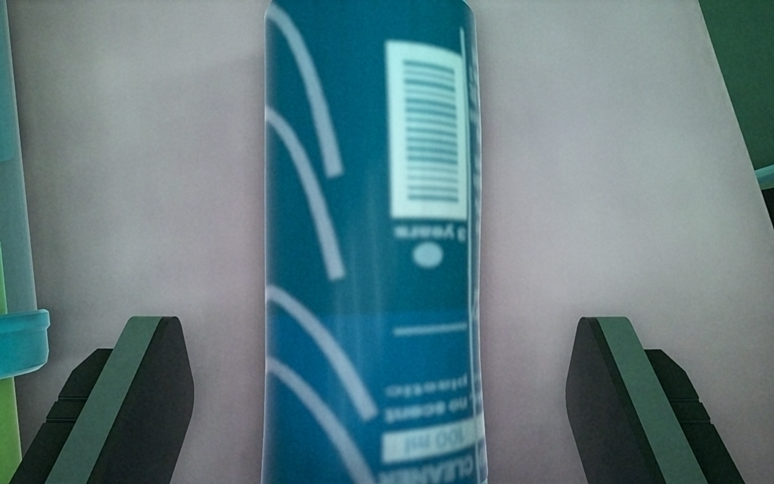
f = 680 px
**Does aligning the hand with the spot at <133, 218> involve moving right?**
No

**If I wanted my jaws lined up with the spot at <433, 238>, how far would I slide sideways?**
0.9 centimetres right

**Determine whether the spot at <256, 451> is within 7 centimetres of the end-effector fingertips.**
Yes

**Looking down the gripper's axis, how far ahead of the tips is the spot at <433, 238>?**
Approx. 0.5 centimetres

**how far in front of the tool tip is the spot at <133, 218>, along the approach**
Approx. 3.7 centimetres

